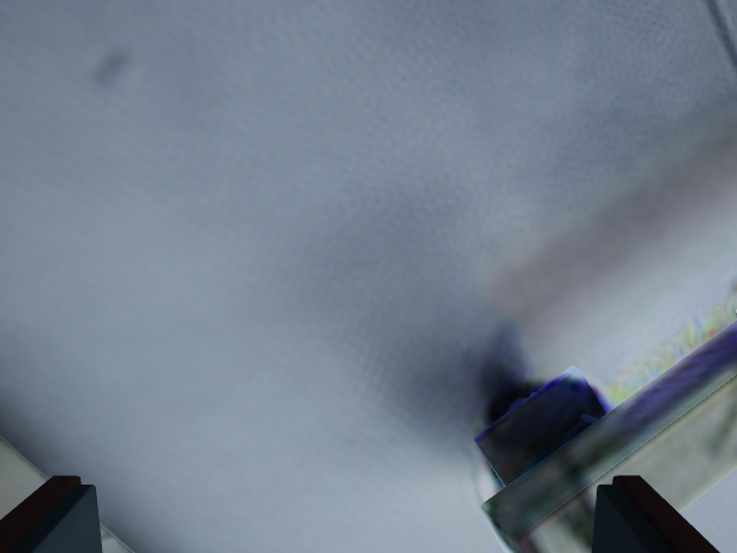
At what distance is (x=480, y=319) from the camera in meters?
0.202

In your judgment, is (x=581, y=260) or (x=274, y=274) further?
(x=581, y=260)

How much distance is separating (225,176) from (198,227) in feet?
0.063

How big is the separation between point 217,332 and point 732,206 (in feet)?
0.725

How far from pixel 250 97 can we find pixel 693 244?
19.0 cm

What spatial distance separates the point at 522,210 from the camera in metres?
0.205

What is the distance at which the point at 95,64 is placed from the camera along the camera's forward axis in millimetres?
168

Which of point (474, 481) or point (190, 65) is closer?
point (190, 65)

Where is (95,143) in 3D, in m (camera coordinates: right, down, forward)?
(-0.087, -0.042, 0.168)

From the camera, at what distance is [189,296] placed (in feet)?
0.579

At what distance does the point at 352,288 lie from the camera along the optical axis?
7.48 inches

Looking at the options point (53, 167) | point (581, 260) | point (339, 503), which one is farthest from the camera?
point (581, 260)

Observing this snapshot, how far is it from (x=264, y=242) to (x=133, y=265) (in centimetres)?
4.3

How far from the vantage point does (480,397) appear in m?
0.203

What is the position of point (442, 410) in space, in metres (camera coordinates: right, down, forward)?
(0.028, 0.051, 0.200)

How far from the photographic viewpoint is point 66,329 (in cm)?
16.8

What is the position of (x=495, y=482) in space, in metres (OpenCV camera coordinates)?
(0.049, 0.080, 0.206)

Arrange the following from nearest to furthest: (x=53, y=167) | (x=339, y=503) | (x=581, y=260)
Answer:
(x=53, y=167) < (x=339, y=503) < (x=581, y=260)

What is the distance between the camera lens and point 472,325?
20.2 cm

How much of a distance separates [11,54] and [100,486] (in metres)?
0.138

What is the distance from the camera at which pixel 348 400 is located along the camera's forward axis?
191mm

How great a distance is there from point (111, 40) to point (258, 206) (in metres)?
0.069

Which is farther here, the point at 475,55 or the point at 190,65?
the point at 475,55
